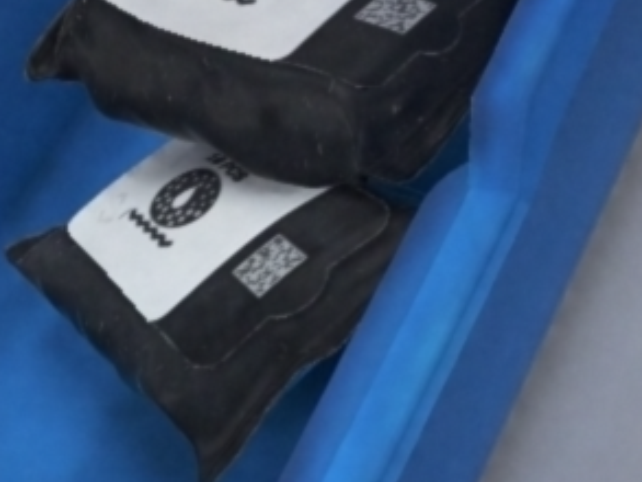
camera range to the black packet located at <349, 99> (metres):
0.302
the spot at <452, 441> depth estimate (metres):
0.261
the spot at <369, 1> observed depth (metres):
0.325
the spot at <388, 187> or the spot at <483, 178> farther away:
spot at <388, 187>
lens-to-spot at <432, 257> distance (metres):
0.235
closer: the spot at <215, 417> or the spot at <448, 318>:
spot at <448, 318>
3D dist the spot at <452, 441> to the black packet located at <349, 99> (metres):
0.081
